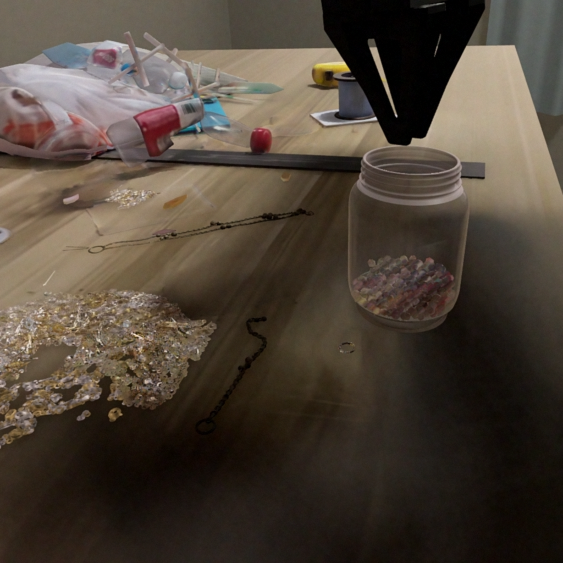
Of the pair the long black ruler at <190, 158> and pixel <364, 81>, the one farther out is the long black ruler at <190, 158>.
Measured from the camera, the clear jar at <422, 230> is 0.354m away.
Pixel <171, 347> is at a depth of 0.399m.
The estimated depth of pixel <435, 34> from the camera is 0.284m.
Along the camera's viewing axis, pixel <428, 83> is 0.325m out.
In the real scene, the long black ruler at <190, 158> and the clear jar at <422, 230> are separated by 0.473m, point to point.
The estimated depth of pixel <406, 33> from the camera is 0.280m.
